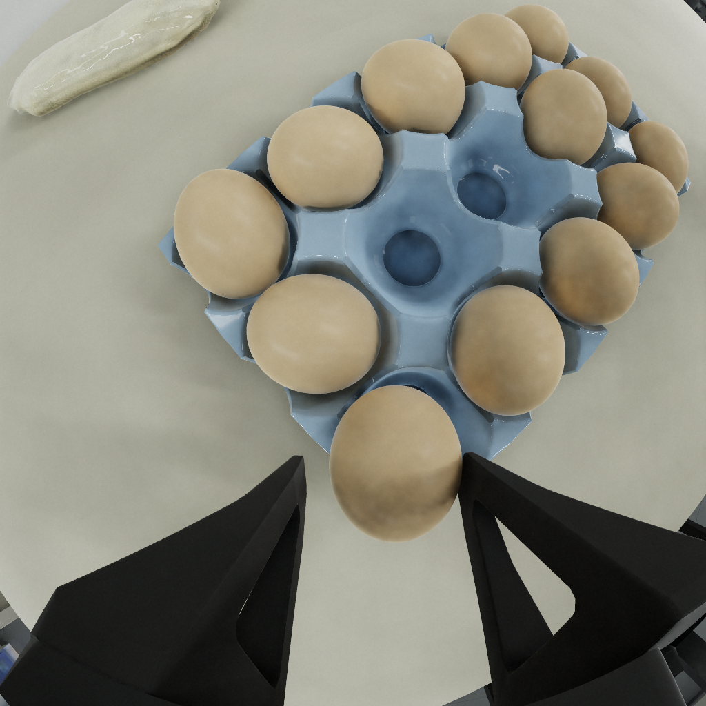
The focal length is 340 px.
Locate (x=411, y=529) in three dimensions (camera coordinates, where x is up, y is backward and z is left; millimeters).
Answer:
(-46, -81, -15)

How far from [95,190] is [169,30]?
4.59 inches

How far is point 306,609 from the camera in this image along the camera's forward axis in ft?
0.482

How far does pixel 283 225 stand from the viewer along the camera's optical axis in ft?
0.365

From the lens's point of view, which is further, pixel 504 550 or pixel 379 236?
pixel 379 236

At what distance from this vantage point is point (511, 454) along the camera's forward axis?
0.144 metres

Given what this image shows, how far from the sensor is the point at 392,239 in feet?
0.453

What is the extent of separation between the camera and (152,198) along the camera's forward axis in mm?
147

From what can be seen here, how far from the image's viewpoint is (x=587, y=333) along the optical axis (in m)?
0.106

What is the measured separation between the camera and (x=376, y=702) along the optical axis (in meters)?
0.147

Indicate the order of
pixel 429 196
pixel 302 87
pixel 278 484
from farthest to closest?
1. pixel 302 87
2. pixel 429 196
3. pixel 278 484

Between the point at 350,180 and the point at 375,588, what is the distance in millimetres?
181

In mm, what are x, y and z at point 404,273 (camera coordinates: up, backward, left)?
(33, -139, -21)

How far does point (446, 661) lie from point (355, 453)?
183 millimetres

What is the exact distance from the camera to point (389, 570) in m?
0.146

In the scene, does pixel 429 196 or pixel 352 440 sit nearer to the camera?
pixel 352 440

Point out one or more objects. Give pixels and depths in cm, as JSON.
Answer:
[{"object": "brown egg", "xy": [373, 442], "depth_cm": 8.6}]
